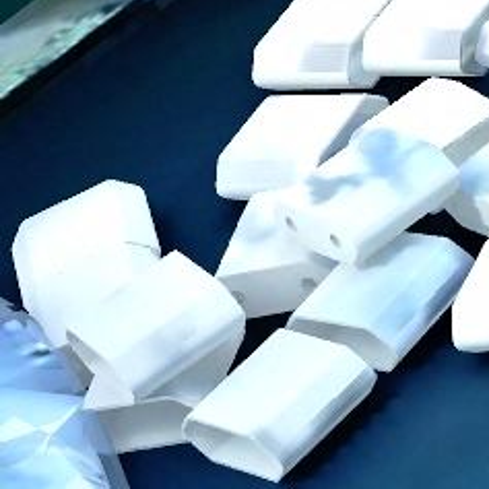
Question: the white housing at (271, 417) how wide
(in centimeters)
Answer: 3.9

